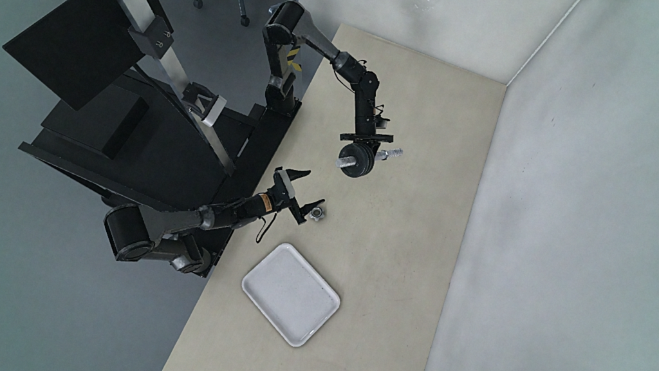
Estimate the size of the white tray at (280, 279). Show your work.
Actual span ≈ 26.5 cm
Edges: (261, 261), (320, 327)
Span in the image = √((320 - 261)² + (327 - 261)²) = 89 px
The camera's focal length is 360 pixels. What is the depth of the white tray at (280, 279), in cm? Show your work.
Depth = focal length · actual span / span in the image = 360 · 26.5 / 89 = 107.2 cm
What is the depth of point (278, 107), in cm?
125.8
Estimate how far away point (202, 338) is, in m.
1.06
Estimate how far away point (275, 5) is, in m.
2.38
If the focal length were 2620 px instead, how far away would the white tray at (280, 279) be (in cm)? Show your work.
Depth = focal length · actual span / span in the image = 2620 · 26.5 / 89 = 780.1 cm
